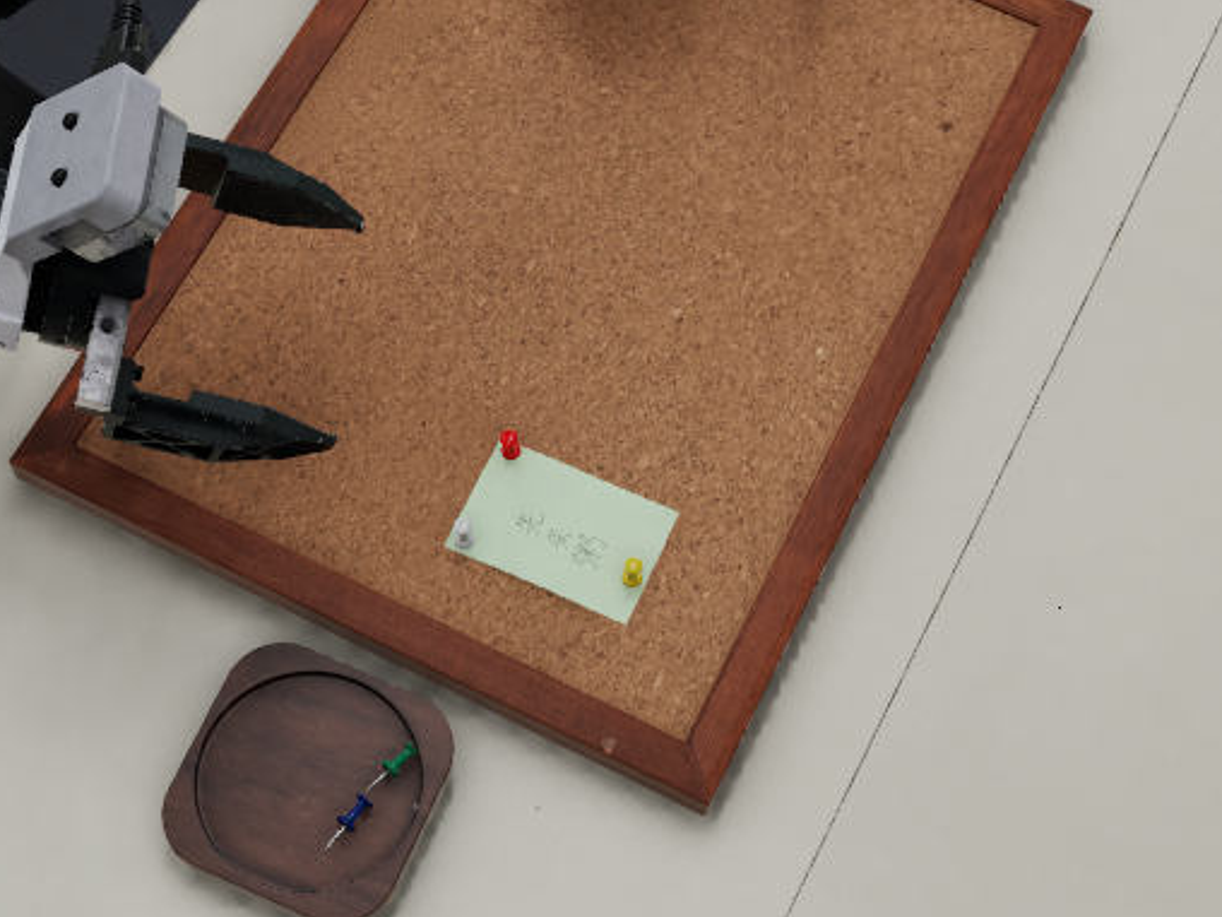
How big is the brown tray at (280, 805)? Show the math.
Real span ≈ 9.2 cm
Edge pixels: (255, 899), (360, 671)
Apparent span = sqrt((360 - 255)^2 + (899 - 671)^2) = 251 px
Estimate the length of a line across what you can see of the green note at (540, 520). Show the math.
Real span ≈ 7.5 cm
Edge pixels: (473, 491), (651, 568)
Apparent span = sqrt((651 - 473)^2 + (568 - 491)^2) = 194 px
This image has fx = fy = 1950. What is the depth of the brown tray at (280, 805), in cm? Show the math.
Depth = focal length * real span / apparent span = 1950 * 9.2 / 251 = 71.5 cm
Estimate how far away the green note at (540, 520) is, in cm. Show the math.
Depth = focal length * real span / apparent span = 1950 * 7.5 / 194 = 75.4 cm
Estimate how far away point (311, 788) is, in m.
0.714
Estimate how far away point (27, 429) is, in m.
0.776
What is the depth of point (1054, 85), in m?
0.831
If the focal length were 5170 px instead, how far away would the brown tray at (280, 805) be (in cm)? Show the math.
Depth = focal length * real span / apparent span = 5170 * 9.2 / 251 = 189.5 cm
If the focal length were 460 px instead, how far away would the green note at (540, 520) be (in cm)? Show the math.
Depth = focal length * real span / apparent span = 460 * 7.5 / 194 = 17.8 cm
